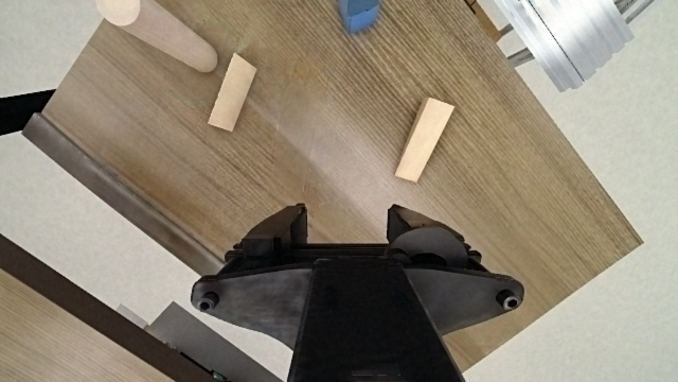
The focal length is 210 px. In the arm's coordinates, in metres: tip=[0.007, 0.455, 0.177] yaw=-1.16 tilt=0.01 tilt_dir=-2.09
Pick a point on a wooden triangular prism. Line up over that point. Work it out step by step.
Wooden triangular prism: at (230, 114)
Where the gripper would land: (342, 184)
Offset right in the image ≈ -0.122 m
Offset up in the image ≈ 0.080 m
Image right, in the arm's axes = (cos(yaw), sin(yaw)) = (cos(-1.16), sin(-1.16)) = (0.399, -0.917)
Image up, in the arm's axes = (-sin(yaw), cos(yaw)) = (0.917, 0.399)
Move = offset right · image right + offset up · image up = -0.122 · (0.399, -0.917) + 0.080 · (0.917, 0.399) = (0.025, 0.144) m
Goal = tip + move = (0.007, 0.455) + (0.025, 0.144) = (0.032, 0.599) m
Distance to move = √(0.025² + 0.144²) = 0.146 m
Already lined up (within 0.02 m)? 0.146 ≥ 0.02, so no
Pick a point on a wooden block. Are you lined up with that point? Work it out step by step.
Wooden block: at (428, 129)
Where the gripper would land: (342, 184)
Offset right in the image ≈ 0.094 m
Offset up in the image ≈ 0.063 m
Image right, in the arm's axes = (cos(yaw), sin(yaw)) = (cos(-1.16), sin(-1.16)) = (0.399, -0.917)
Image up, in the arm's axes = (-sin(yaw), cos(yaw)) = (0.917, 0.399)
Move = offset right · image right + offset up · image up = 0.094 · (0.399, -0.917) + 0.063 · (0.917, 0.399) = (0.095, -0.061) m
Goal = tip + move = (0.007, 0.455) + (0.095, -0.061) = (0.102, 0.394) m
Distance to move = √(0.095² + (-0.061)²) = 0.113 m
Lined up (within 0.02 m)? 0.113 ≥ 0.02, so no
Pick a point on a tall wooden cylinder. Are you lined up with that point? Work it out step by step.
Tall wooden cylinder: at (136, 18)
Where the gripper would land: (342, 184)
Offset right in the image ≈ -0.138 m
Offset up in the image ≈ 0.128 m
Image right, in the arm's axes = (cos(yaw), sin(yaw)) = (cos(-1.16), sin(-1.16)) = (0.399, -0.917)
Image up, in the arm's axes = (-sin(yaw), cos(yaw)) = (0.917, 0.399)
Move = offset right · image right + offset up · image up = -0.138 · (0.399, -0.917) + 0.128 · (0.917, 0.399) = (0.062, 0.178) m
Goal = tip + move = (0.007, 0.455) + (0.062, 0.178) = (0.069, 0.633) m
Distance to move = √(0.062² + 0.178²) = 0.188 m
Lined up (within 0.02 m)? 0.188 ≥ 0.02, so no
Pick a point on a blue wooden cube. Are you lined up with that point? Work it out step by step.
Blue wooden cube: at (367, 20)
Where the gripper would land: (342, 184)
Offset right in the image ≈ 0.024 m
Offset up in the image ≈ 0.167 m
Image right, in the arm's axes = (cos(yaw), sin(yaw)) = (cos(-1.16), sin(-1.16)) = (0.399, -0.917)
Image up, in the arm's axes = (-sin(yaw), cos(yaw)) = (0.917, 0.399)
Move = offset right · image right + offset up · image up = 0.024 · (0.399, -0.917) + 0.167 · (0.917, 0.399) = (0.163, 0.045) m
Goal = tip + move = (0.007, 0.455) + (0.163, 0.045) = (0.170, 0.500) m
Distance to move = √(0.163² + 0.045²) = 0.169 m
Lined up (within 0.02 m)? 0.169 ≥ 0.02, so no
